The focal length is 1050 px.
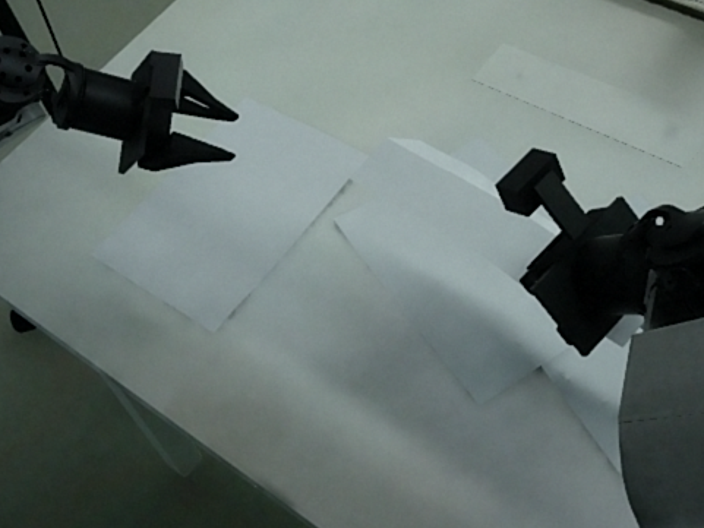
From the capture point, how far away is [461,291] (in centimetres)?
116.4

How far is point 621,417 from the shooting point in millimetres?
630

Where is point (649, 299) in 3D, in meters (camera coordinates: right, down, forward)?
(0.188, 0.022, 0.674)

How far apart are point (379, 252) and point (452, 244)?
0.084 meters

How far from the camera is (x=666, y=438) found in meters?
0.598

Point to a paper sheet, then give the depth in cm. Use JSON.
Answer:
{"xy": [259, 204], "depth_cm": 128.4}

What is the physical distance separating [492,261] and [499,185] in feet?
0.484

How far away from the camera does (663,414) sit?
0.605m

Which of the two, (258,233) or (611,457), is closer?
(611,457)

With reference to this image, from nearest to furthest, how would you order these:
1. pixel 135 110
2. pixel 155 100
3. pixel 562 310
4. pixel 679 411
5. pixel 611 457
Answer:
pixel 679 411
pixel 562 310
pixel 155 100
pixel 135 110
pixel 611 457

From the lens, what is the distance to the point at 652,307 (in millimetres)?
667

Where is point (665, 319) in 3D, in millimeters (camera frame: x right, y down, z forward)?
(198, 35, 671)

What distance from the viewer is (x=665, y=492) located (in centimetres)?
59.0

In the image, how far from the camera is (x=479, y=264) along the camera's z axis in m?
1.180

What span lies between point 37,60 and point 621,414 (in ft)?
1.898

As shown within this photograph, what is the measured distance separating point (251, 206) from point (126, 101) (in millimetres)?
351

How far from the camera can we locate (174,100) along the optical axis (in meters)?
0.893

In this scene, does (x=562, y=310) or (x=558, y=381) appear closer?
(x=562, y=310)
